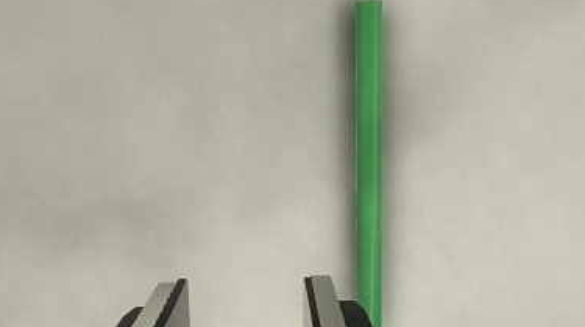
Prompt: which direction should the robot hand go, and how much, to face the spot at pixel 122,21 straight on
Use a full sentence.
Response: The gripper is lined up with the spot at pixel 122,21 once it moves 41 mm to the left and 76 mm up.

Prompt: does the gripper need to shift left to line up with the green stick
Write 1 for yes and 0 for no.
Response: 0

